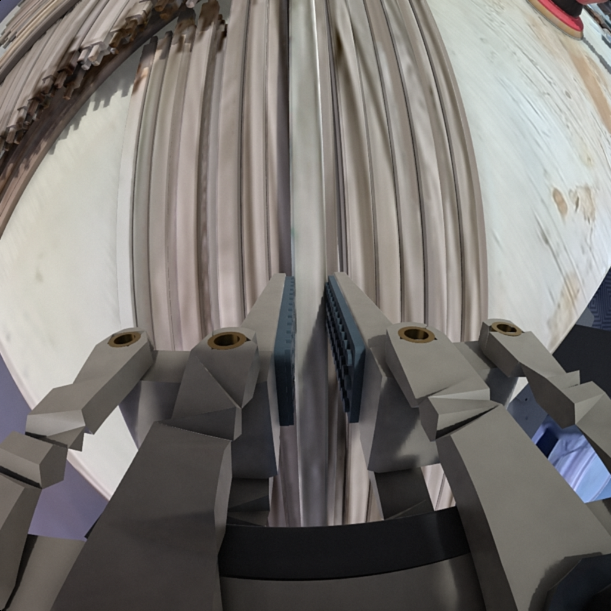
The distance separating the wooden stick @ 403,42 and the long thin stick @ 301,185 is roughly 13.6 cm.
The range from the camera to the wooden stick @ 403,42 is 12.4 cm.
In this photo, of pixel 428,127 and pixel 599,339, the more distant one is pixel 599,339.
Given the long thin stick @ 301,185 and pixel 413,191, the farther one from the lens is pixel 413,191.
